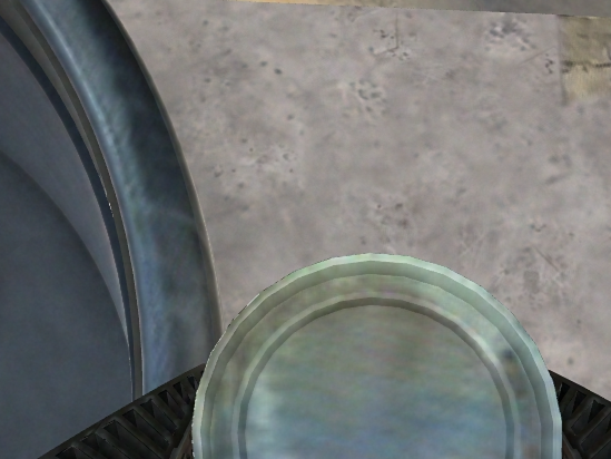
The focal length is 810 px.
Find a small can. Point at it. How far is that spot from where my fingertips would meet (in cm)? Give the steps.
Where the fingertips would meet: pixel (367, 362), depth ≈ 15.0 cm
Small can: pixel (313, 440), depth ≈ 11.4 cm
Ahead = object depth − fingertip depth = 11.4 − 15.0 = -3.6 cm
Right of the fingertips ≈ -0.9 cm
Down from the fingertips ≈ 0.9 cm
Total distance = √(ahead² + right² + down²) = √((-3.6)² + (-0.9)² + 0.9²) = 3.8 cm
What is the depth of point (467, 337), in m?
0.117
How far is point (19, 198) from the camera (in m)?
0.386
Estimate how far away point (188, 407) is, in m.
0.125
